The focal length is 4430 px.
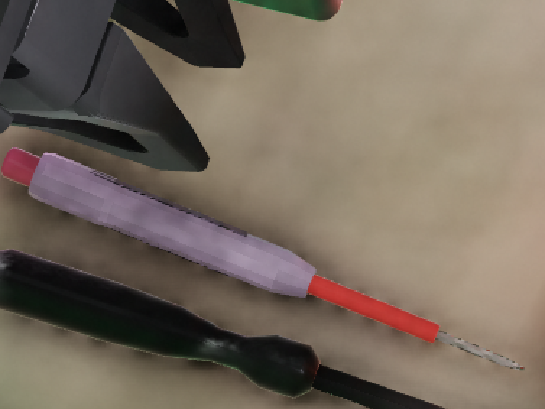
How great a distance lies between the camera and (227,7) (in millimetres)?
977

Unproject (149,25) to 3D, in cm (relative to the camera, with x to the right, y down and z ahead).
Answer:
(-2.7, -4.0, 98.8)

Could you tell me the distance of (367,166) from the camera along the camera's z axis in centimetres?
105.9

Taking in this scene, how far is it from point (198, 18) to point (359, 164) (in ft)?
0.317

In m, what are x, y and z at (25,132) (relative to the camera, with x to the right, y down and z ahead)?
(-0.059, -0.017, 1.058)

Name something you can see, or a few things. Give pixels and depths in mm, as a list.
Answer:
- black handled screwdriver (127, 314): 1028 mm

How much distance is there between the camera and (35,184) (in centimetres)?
104.3

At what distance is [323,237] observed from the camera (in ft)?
3.454

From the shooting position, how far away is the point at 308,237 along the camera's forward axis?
1.053 m

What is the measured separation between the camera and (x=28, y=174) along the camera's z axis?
1.045 meters

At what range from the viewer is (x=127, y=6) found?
3.229 feet

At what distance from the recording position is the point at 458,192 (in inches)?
41.65
